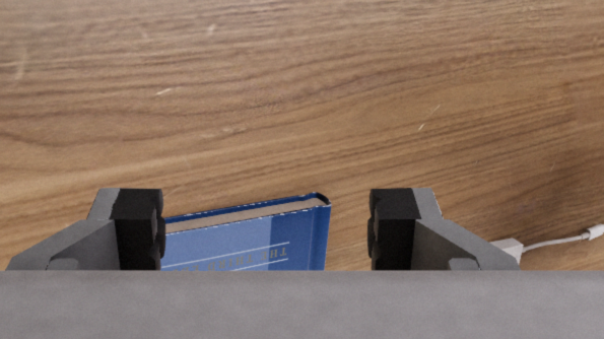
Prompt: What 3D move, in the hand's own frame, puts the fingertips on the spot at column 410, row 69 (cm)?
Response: 9.4 centimeters right, 8.7 centimeters down, 33.4 centimeters forward

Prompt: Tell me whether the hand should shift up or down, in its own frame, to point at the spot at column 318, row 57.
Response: down

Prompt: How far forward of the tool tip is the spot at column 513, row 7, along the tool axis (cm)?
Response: around 37.4 centimeters

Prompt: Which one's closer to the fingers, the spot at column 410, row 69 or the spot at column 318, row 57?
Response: the spot at column 318, row 57

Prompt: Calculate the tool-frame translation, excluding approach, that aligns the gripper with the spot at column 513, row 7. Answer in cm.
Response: 17.1 centimeters right, 5.5 centimeters down

